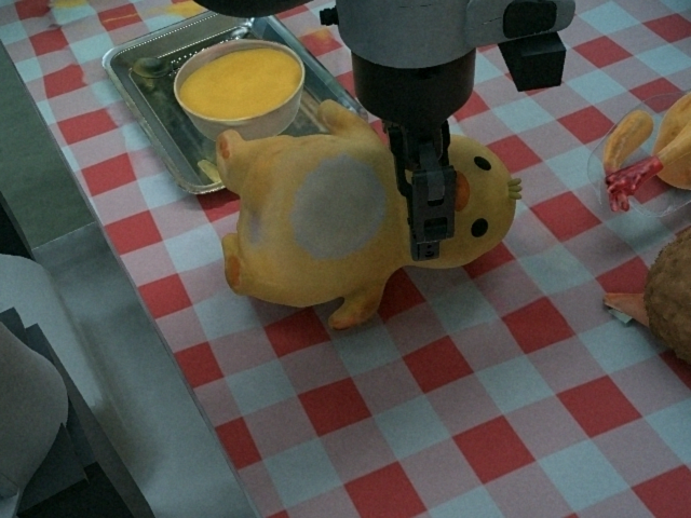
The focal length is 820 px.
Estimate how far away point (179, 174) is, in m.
0.711
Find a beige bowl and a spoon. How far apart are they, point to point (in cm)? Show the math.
Beige bowl: at (274, 126), depth ~ 71.5 cm
Spoon: at (139, 67), depth ~ 82.8 cm
Gap in the image plane ~ 16.6 cm
Depth gap = 82.8 - 71.5 = 11.3 cm
Distance = sqrt(gap in the image plane**2 + depth gap**2) = sqrt(16.6**2 + 11.3**2) = 20.1 cm
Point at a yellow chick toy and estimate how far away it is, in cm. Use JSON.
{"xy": [290, 255], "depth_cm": 54.2}
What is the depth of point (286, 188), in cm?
53.8
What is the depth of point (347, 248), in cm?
54.6
